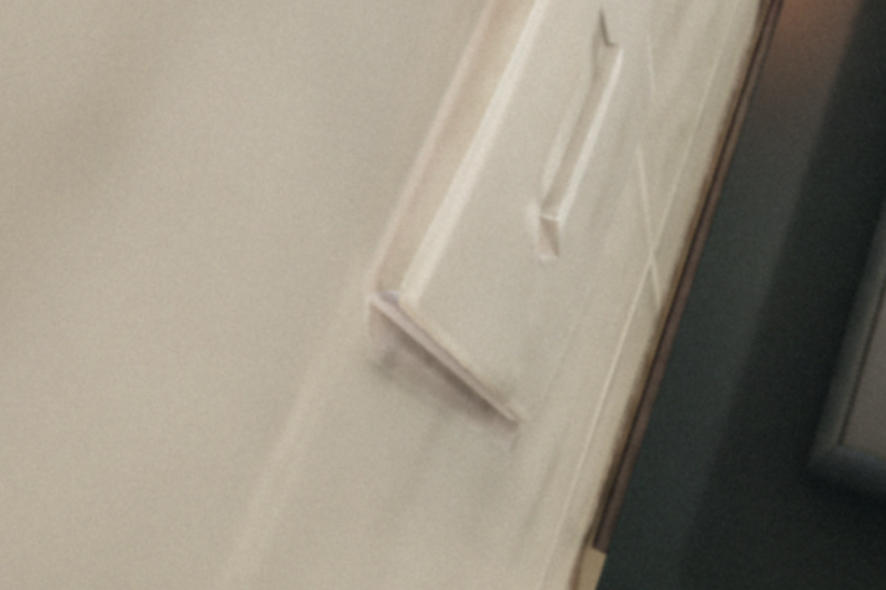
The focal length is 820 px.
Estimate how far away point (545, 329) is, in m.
0.21
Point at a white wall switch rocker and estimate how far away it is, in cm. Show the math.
Pixel: (560, 222)
Edges: (547, 238), (620, 45)
Size in the image = √((620 - 547)² + (238 - 45)²) = 206 px
Physical size ≈ 4.6 cm
Distance = focal length × physical size / size in the image = 820 × 4.6 / 206 = 18.3 cm
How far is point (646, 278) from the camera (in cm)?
39.7
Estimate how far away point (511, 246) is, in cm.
16.3
